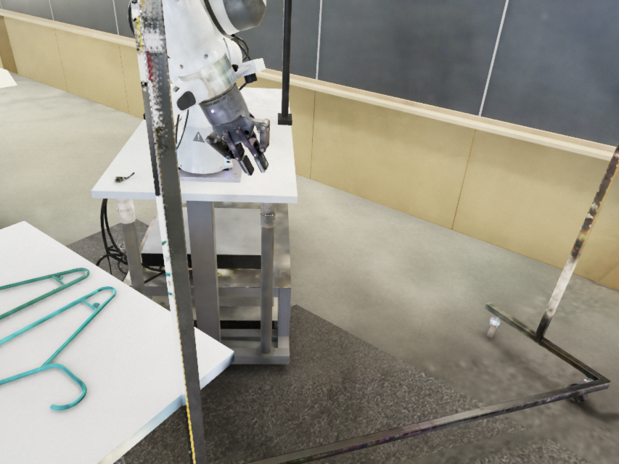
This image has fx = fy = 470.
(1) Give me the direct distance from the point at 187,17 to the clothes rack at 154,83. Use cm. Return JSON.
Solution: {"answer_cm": 26.2}
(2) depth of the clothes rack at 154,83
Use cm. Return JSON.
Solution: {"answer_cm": 49.7}
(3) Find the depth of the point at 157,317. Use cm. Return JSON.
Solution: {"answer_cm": 93.4}
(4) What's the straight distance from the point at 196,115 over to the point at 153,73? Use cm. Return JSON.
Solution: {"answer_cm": 90.2}
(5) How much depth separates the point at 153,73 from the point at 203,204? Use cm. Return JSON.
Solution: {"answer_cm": 95.8}
